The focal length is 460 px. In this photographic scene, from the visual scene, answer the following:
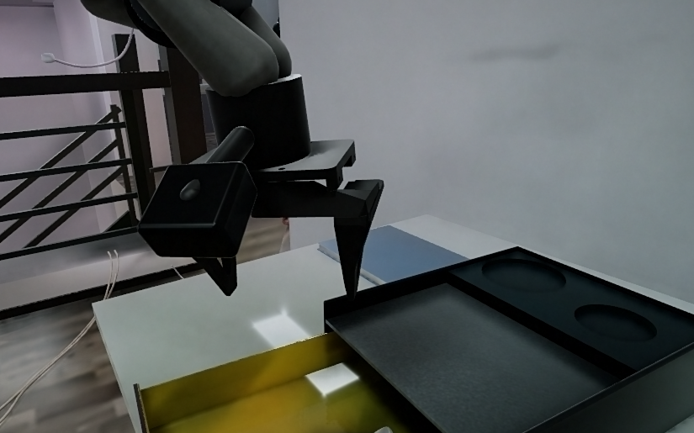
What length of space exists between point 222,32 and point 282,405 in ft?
0.97

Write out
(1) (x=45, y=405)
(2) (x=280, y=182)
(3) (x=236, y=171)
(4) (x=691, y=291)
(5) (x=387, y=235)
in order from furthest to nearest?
(1) (x=45, y=405), (5) (x=387, y=235), (4) (x=691, y=291), (2) (x=280, y=182), (3) (x=236, y=171)

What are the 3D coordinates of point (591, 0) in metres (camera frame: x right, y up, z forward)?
(0.302, 0.268, 0.603)

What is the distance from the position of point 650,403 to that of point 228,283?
1.038 ft

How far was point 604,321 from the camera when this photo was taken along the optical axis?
1.311 ft

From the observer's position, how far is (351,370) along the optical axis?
1.403 ft

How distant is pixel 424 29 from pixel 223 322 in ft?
2.01

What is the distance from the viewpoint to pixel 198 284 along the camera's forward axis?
2.016 ft

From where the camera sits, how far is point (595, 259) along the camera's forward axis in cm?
65.5

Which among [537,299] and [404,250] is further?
[404,250]

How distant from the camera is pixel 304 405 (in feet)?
1.25

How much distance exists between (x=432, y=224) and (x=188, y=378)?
1.878ft

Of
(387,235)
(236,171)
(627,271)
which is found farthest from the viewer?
(387,235)

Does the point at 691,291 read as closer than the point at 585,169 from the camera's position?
Yes

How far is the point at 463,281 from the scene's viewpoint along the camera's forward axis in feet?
1.52

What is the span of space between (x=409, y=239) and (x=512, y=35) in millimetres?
335

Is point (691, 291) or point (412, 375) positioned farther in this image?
point (691, 291)

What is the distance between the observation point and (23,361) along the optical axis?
163.3cm

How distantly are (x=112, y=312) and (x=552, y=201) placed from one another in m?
0.62

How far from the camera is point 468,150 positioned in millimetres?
796

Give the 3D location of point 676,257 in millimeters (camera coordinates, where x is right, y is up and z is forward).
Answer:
(393, -50, 577)

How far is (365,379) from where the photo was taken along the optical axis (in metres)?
0.41

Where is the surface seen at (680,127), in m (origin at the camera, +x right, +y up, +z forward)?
(0.377, 0.100, 0.551)
